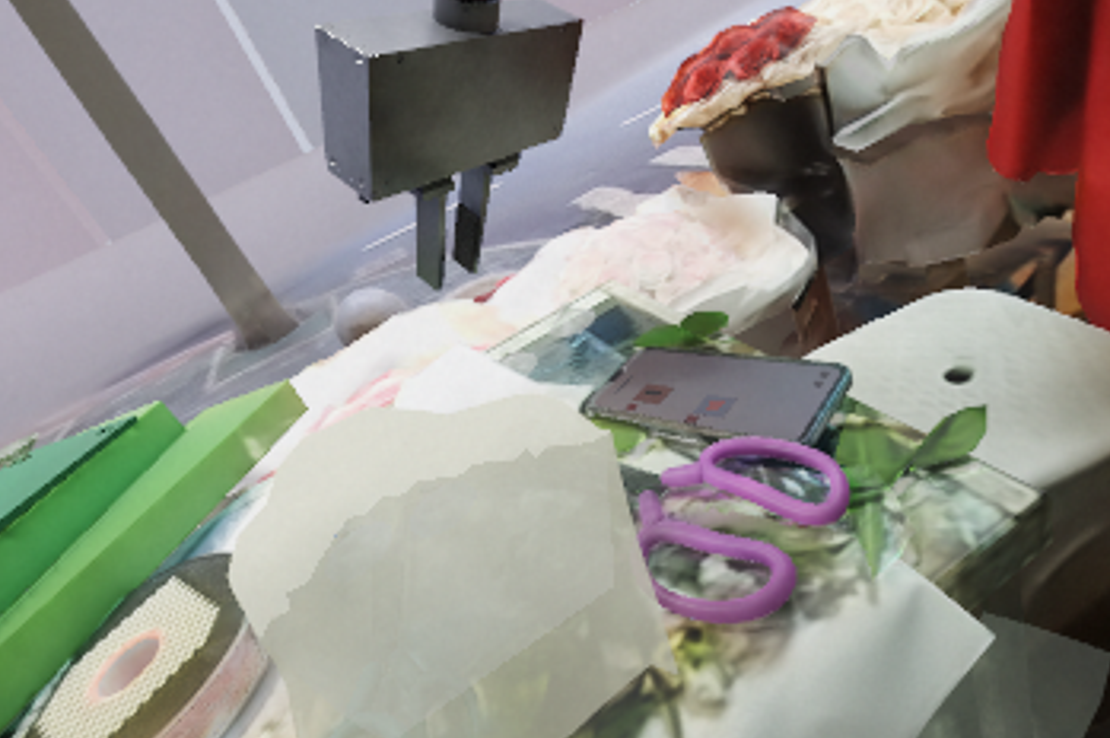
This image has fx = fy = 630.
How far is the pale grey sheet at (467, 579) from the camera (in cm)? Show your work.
Actual span ≈ 18.4 cm
Edges: (258, 638), (635, 533)
Span in pixels = √((635 − 258)² + (638 − 533)²) = 391 px
Distance = focal length × actual span ÷ span in pixels = 630 × 18.4 ÷ 391 = 29.6 cm
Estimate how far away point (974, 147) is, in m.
1.018
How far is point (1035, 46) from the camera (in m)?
0.607
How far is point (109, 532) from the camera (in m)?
0.427
